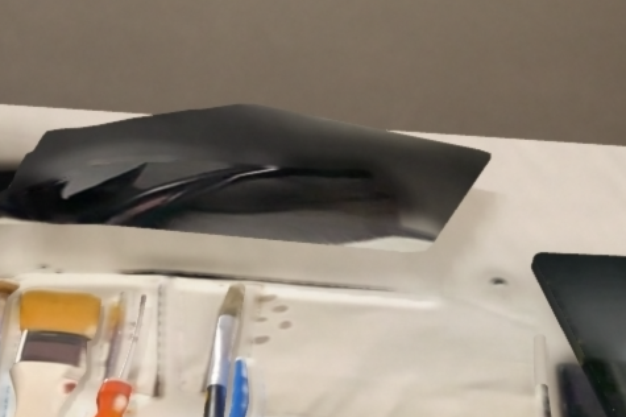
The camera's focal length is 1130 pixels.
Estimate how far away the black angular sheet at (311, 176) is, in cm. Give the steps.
True span ~ 21.1 cm
Edge pixels: (23, 157), (471, 188)
Span in the image = sqrt((471 - 23)**2 + (188 - 157)**2) = 449 px
Distance from the camera = focal length * true span / span in the image = 1130 * 21.1 / 449 = 53.1 cm
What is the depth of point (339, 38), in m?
0.788
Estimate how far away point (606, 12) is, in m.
0.786
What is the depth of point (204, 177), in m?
0.510
